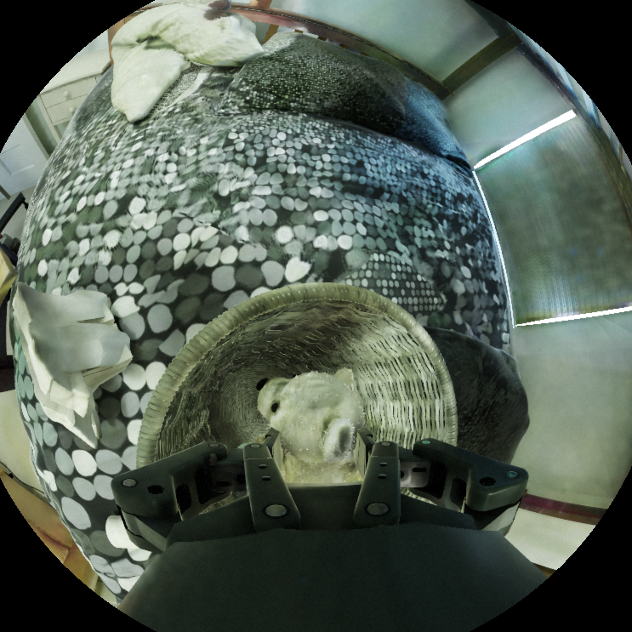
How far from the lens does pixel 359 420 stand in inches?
5.28

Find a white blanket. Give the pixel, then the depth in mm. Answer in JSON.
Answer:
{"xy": [134, 111], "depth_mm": 277}

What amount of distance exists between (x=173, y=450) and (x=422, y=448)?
0.579ft

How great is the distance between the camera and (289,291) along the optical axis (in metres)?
0.156

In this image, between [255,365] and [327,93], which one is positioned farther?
[327,93]

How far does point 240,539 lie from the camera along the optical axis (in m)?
0.019

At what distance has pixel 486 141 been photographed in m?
0.748

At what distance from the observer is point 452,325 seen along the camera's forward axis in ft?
1.923

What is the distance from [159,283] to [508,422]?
2.591 ft

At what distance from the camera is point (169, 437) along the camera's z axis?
0.142 m

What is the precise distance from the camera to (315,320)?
221 mm

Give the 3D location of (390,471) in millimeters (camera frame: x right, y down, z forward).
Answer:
(24, 51, 66)

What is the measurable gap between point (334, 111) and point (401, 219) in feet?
1.192

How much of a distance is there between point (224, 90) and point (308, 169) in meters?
0.377

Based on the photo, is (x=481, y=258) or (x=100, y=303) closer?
(x=100, y=303)

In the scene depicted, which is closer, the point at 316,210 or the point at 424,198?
the point at 316,210

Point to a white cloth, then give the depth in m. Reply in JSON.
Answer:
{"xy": [71, 350], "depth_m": 0.159}

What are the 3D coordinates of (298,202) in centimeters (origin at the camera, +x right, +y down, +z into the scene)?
(-3.4, -21.9, 43.6)

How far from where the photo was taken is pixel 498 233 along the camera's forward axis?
837mm
